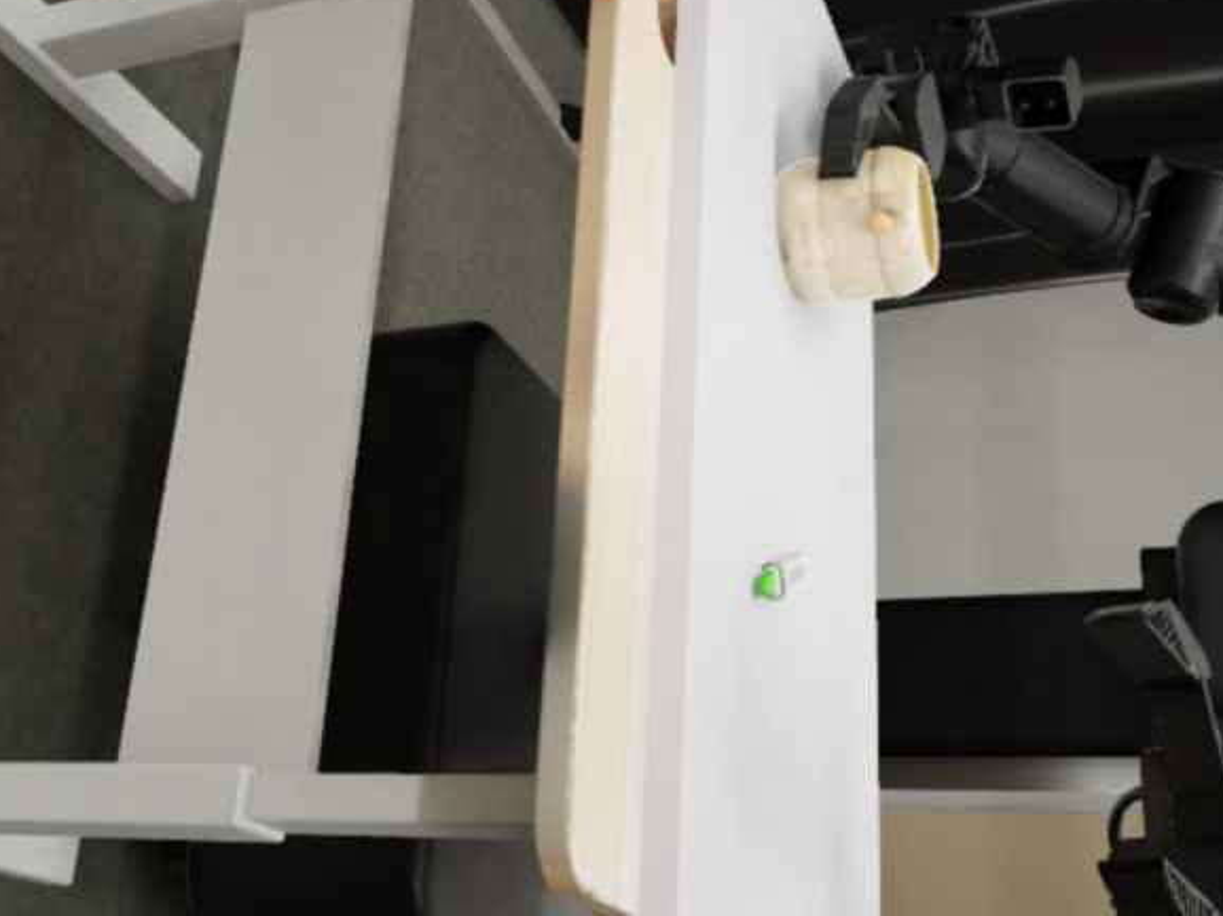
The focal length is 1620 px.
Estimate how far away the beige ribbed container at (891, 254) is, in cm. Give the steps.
Actual size ≈ 8.9 cm
Edges: (849, 177), (866, 300)
Size in pixels = √((866 − 849)² + (300 − 177)²) = 124 px
Distance = focal length × actual size / size in pixels = 1620 × 8.9 / 124 = 116.3 cm
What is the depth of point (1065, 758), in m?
1.415
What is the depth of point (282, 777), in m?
1.010
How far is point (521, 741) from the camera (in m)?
1.506
